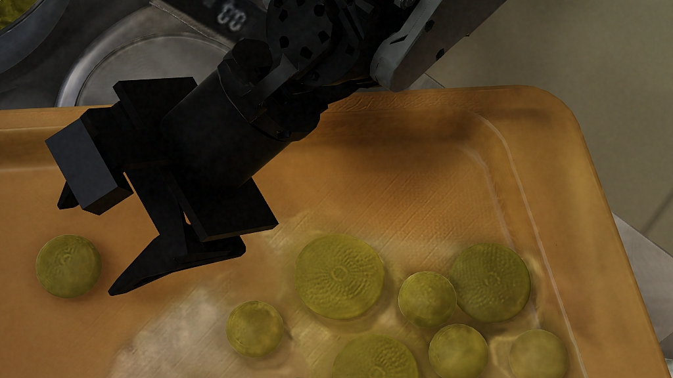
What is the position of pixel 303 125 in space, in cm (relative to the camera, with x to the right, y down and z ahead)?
(-1.8, -3.4, 91.7)

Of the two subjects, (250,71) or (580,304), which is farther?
(580,304)

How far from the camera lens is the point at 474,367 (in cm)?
99.8

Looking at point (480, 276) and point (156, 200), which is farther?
point (480, 276)

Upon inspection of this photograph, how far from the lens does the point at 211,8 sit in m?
1.224

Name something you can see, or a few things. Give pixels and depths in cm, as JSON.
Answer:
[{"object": "dough ball", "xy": [64, 259], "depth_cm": 99.8}, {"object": "green flat disc", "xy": [505, 294], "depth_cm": 102.7}]

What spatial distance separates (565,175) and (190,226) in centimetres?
24.2

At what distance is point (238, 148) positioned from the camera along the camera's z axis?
3.000ft

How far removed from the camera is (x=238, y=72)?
894 mm

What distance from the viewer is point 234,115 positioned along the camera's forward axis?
2.967 feet

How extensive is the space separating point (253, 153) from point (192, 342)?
5.82 inches

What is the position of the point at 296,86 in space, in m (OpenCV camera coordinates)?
(-0.022, -0.056, 0.943)

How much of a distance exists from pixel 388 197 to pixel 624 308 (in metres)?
0.158

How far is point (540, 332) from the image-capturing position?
3.312 ft

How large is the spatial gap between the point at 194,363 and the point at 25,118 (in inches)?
7.04

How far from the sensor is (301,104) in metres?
0.929

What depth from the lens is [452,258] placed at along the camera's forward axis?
1.042 metres

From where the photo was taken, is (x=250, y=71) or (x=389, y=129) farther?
(x=389, y=129)
